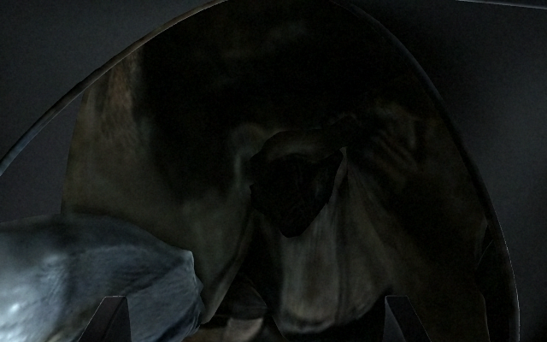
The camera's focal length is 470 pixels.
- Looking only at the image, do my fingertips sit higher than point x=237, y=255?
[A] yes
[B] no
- [B]
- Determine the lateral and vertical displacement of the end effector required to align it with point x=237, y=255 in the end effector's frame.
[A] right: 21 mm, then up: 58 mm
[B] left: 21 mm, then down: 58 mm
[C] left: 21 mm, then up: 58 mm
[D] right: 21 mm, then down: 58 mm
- [B]
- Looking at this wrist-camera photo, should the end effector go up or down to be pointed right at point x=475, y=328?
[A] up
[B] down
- [B]
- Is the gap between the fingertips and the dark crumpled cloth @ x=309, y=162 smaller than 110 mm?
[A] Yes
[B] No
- [B]
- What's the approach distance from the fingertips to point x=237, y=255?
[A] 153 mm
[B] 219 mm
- [A]
